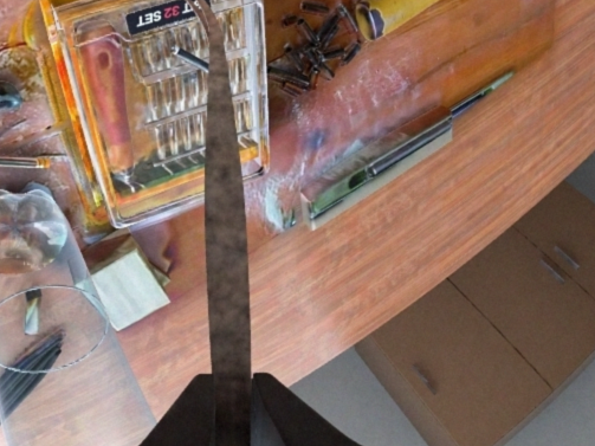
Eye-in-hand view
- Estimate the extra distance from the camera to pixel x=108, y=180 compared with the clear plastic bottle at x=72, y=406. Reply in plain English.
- Around 86 mm, I think.
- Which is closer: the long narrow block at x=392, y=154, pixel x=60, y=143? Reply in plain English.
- Pixel x=60, y=143 is closest.
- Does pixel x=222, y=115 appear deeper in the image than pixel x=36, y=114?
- no
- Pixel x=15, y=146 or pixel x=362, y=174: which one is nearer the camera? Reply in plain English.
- Pixel x=15, y=146 is closer to the camera.
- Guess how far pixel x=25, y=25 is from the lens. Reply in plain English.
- That's 187 mm.
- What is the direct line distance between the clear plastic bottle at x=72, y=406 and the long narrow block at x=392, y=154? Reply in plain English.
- It's about 275 mm.
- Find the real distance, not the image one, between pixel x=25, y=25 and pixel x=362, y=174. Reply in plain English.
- The distance is about 239 mm.
